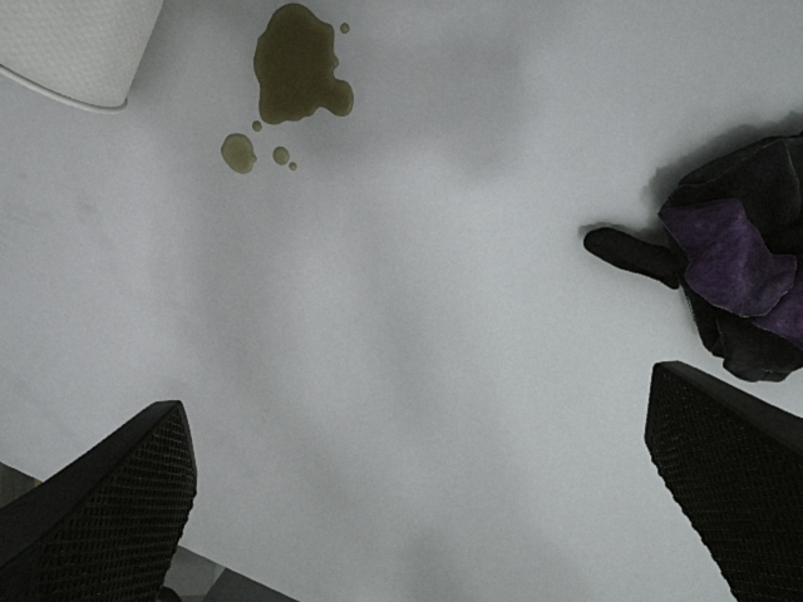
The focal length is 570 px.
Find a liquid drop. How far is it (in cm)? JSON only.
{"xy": [242, 159], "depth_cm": 29.1}
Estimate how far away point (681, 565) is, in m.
0.301
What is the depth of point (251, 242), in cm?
30.7
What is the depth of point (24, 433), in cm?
40.8
